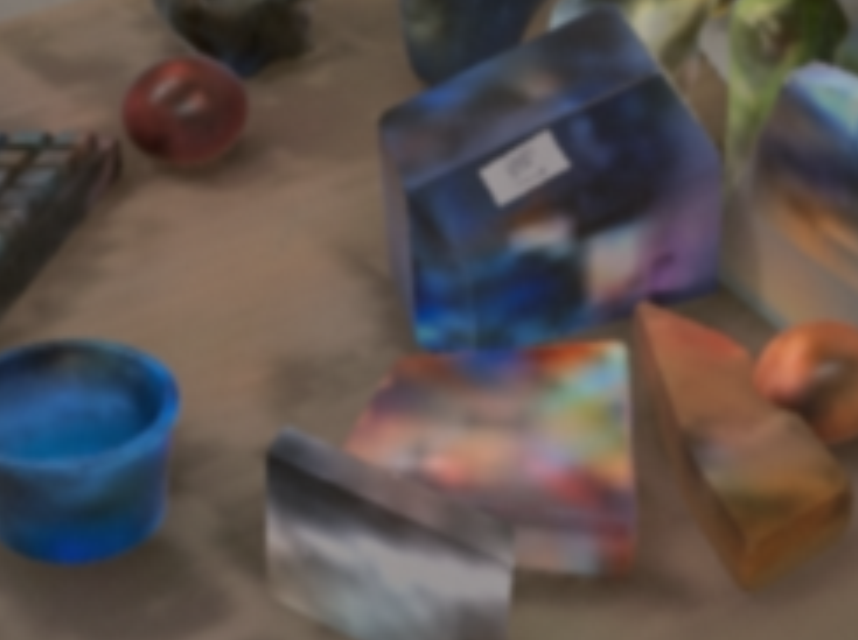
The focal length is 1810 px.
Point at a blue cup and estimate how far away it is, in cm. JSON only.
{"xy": [57, 477], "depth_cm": 54.3}
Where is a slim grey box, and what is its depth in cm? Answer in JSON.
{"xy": [453, 578], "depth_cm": 50.2}
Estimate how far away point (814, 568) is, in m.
0.565
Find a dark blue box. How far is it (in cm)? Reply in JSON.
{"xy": [534, 197], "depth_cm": 64.6}
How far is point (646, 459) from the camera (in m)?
0.612
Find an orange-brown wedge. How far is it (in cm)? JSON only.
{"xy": [775, 480], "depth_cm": 56.8}
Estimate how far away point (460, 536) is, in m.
0.495
